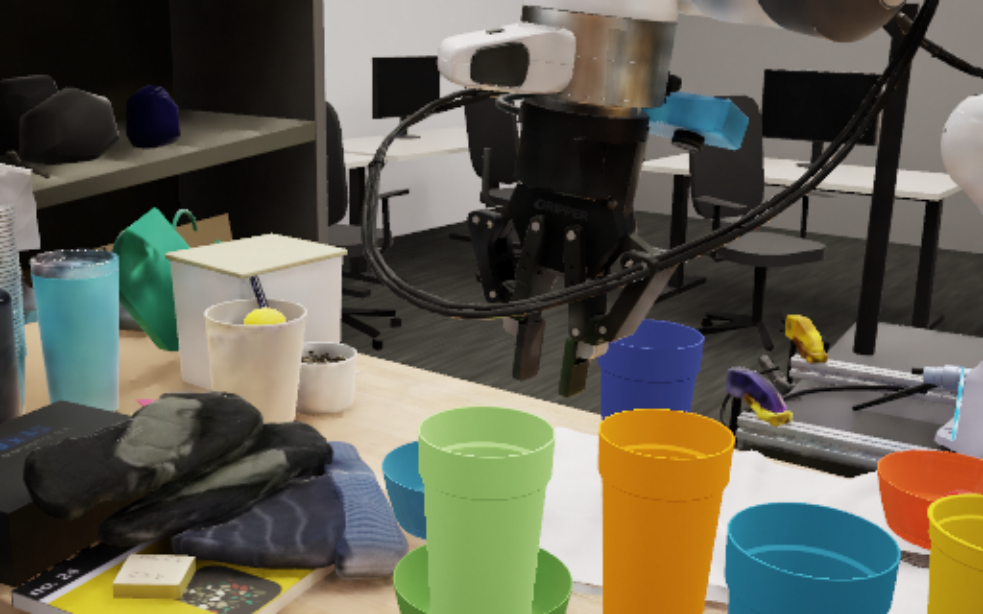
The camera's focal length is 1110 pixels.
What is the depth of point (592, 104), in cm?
60.9
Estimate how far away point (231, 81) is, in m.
2.318
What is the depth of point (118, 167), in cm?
186.1
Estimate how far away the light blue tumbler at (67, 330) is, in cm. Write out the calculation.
Actual size ≈ 7.5 cm
Opposite edges: (38, 330), (118, 330)
Size in pixels = 118 - 38 = 80 px
Depth = focal length × actual size / size in pixels = 1110 × 7.5 / 80 = 104.1 cm
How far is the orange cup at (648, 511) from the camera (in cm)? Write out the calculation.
Actual size ≈ 7.5 cm
Opposite edges: (602, 511), (719, 511)
Size in pixels = 719 - 602 = 117 px
Depth = focal length × actual size / size in pixels = 1110 × 7.5 / 117 = 71.2 cm
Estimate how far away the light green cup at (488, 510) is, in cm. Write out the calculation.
Actual size ≈ 7.6 cm
Opposite edges: (424, 510), (543, 510)
Size in pixels = 543 - 424 = 119 px
Depth = focal length × actual size / size in pixels = 1110 × 7.6 / 119 = 70.9 cm
